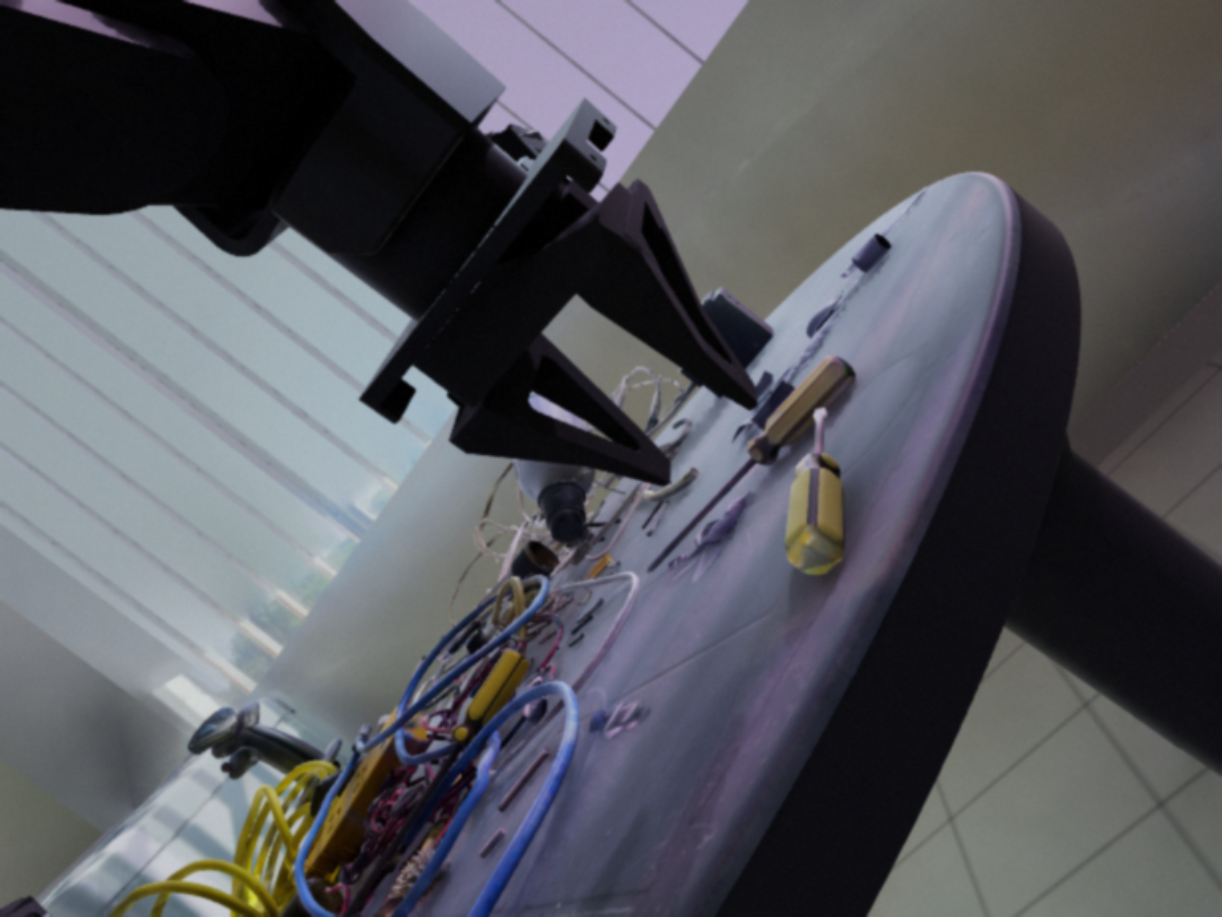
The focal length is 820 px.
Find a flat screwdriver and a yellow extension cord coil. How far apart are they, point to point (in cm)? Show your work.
Flat screwdriver: pixel (820, 472), depth ≈ 29.1 cm
Yellow extension cord coil: pixel (244, 893), depth ≈ 76.6 cm
Difference in the image plane ≈ 57.8 cm
Depth difference = 76.6 − 29.1 = 47.5 cm
Total distance = √(difference in the image plane² + depth difference²) = √(57.8² + 47.5²) = 74.8 cm
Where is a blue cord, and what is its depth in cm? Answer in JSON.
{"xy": [398, 726], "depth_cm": 58.9}
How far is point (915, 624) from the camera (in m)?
0.23
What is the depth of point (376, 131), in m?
0.21
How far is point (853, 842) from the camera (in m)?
0.21
